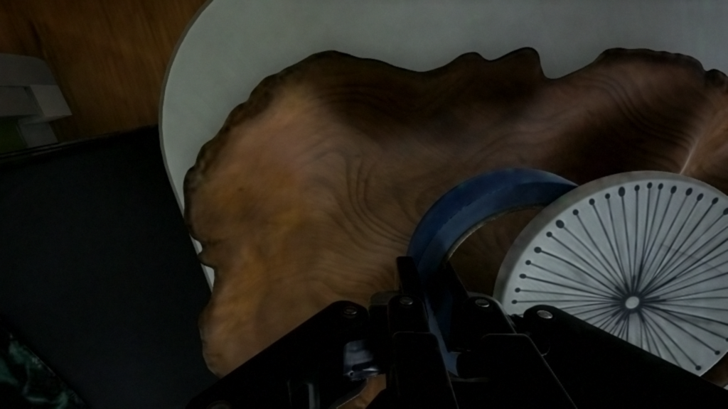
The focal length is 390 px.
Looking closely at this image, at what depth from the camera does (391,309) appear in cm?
12.1

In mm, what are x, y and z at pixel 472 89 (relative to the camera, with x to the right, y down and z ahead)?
(51, -54, 184)

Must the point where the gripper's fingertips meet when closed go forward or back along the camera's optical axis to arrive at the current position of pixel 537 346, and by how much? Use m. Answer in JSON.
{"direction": "back", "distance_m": 0.059}

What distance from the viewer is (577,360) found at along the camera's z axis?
0.389 ft

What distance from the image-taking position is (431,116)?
193mm

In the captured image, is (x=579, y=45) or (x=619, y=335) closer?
(x=619, y=335)

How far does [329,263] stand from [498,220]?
0.102 m

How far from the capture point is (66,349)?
0.485 meters

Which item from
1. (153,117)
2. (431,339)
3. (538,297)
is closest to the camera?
(431,339)

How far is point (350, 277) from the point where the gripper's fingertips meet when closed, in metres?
0.072

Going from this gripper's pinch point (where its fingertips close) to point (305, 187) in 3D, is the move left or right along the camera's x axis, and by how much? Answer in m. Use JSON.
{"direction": "left", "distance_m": 0.056}

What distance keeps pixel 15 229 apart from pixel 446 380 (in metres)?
0.545

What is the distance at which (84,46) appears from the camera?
2.739ft

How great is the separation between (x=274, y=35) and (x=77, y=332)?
0.478m

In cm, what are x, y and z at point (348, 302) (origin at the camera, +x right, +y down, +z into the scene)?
(-0.5, 3.1, 12.5)

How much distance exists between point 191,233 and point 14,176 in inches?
15.39

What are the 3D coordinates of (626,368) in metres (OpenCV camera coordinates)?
(0.067, 0.042, 0.100)

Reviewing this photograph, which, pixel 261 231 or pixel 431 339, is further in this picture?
pixel 261 231

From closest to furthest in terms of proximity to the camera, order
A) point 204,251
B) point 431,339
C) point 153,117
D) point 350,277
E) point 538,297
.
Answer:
point 431,339, point 538,297, point 204,251, point 350,277, point 153,117

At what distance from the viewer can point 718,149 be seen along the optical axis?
0.201 meters

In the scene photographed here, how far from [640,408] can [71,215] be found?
0.528 metres

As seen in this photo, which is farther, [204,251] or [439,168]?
[439,168]

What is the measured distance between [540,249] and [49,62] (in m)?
1.064

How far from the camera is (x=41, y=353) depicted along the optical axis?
0.485 m

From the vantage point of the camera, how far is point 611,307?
153 millimetres

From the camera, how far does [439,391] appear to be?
8.3 centimetres

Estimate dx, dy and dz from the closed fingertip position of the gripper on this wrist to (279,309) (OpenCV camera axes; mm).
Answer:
(-72, 26, 43)
